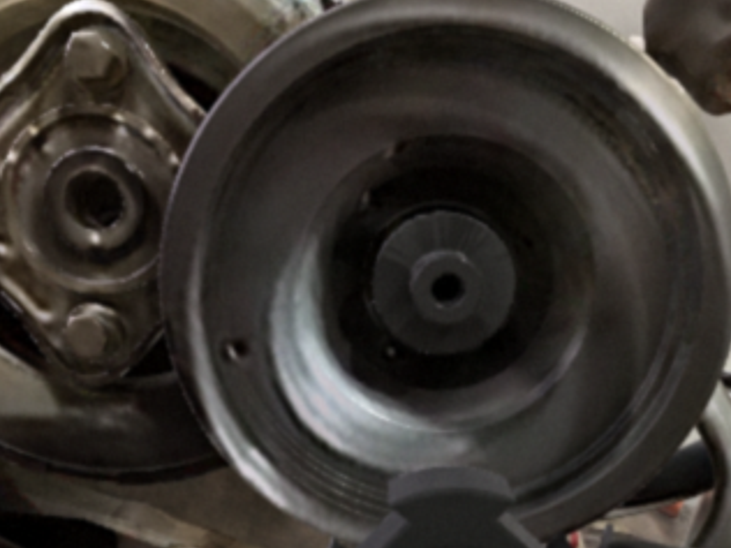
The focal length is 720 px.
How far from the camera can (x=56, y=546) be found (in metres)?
0.224

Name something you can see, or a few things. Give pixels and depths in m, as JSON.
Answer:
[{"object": "round metallic engine component", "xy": [415, 95], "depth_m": 0.133}]

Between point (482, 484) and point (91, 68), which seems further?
point (91, 68)

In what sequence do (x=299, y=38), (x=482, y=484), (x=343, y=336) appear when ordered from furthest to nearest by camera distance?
(x=343, y=336) → (x=299, y=38) → (x=482, y=484)

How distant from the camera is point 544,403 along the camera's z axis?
0.450 ft

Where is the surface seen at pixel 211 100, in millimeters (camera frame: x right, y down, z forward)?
(-33, -37, 160)

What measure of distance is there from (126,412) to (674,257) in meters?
0.118

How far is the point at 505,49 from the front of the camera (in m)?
0.129

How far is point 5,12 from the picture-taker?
0.152m

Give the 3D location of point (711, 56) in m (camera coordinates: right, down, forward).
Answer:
(0.106, -0.066, 0.223)

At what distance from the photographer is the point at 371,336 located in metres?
0.153

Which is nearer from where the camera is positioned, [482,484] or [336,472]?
[482,484]

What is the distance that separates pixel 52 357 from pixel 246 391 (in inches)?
1.85

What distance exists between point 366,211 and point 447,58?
34 mm

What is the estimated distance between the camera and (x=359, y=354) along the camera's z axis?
0.152 meters

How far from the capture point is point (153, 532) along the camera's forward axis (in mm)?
213

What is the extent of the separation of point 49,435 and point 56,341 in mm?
22

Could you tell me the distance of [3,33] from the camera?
0.158 m
